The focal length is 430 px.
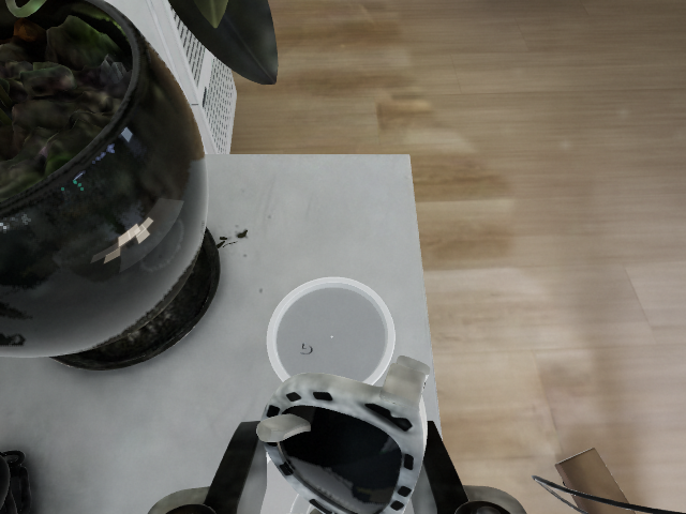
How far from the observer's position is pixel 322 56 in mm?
1608

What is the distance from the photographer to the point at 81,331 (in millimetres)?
261

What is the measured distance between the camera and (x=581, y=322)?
1.064 meters

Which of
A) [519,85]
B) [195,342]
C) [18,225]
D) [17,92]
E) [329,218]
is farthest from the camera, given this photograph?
[519,85]

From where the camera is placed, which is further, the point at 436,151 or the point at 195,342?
the point at 436,151

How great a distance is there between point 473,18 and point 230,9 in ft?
5.761

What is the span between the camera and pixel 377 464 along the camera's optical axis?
106 mm

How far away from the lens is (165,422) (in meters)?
0.361

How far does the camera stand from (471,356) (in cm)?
101.9

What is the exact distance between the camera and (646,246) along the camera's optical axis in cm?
117.9

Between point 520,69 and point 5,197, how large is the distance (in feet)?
5.618

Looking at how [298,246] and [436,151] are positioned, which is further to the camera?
[436,151]

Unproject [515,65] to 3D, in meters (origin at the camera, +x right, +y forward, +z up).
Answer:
(0.632, 1.583, 0.703)

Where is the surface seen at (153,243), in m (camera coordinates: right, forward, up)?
(-0.111, 0.254, 0.008)

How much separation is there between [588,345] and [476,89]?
94.2cm

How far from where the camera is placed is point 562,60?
1601 millimetres

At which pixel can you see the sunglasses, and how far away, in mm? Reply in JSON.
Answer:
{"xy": [302, 431], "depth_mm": 106}

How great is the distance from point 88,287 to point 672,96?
6.206 feet
